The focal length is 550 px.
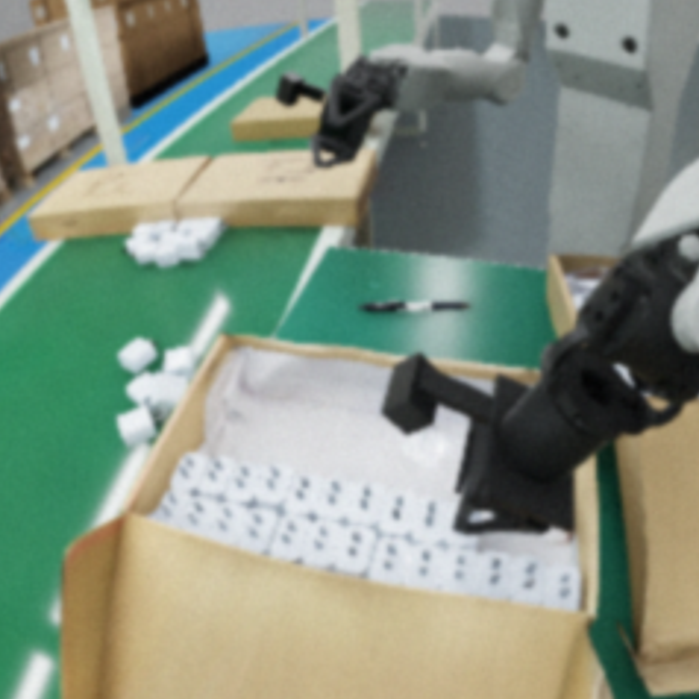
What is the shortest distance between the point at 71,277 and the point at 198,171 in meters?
0.369

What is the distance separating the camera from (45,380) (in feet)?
2.526

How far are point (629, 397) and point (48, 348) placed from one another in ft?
2.805

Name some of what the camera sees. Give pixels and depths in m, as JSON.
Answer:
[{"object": "brown cardboard box", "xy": [215, 192], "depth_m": 1.064}]

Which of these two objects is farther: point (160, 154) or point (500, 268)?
point (160, 154)

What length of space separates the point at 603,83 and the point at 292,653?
2.962 ft

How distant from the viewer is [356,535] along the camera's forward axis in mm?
408

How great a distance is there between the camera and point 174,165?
1202mm

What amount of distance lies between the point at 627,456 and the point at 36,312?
0.968m

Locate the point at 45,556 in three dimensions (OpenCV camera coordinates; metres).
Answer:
(-0.349, 0.236, 0.538)

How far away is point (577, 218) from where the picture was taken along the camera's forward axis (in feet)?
3.234

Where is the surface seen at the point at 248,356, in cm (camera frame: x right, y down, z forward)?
(-11.2, 0.8, 60.3)

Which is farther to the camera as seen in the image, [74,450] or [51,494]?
[74,450]

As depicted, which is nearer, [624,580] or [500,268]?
[624,580]

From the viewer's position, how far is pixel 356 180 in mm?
1029

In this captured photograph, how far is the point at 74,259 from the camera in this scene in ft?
3.448

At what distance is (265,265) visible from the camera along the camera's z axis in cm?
94.8

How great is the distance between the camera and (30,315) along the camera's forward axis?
91.2 centimetres
